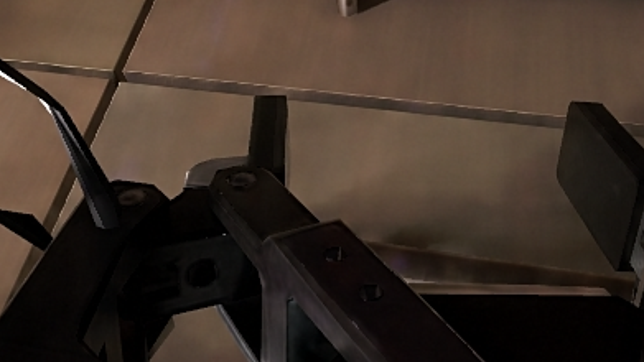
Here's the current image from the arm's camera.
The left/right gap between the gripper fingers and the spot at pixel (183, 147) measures 7 cm left.
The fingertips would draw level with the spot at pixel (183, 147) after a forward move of 7 cm.
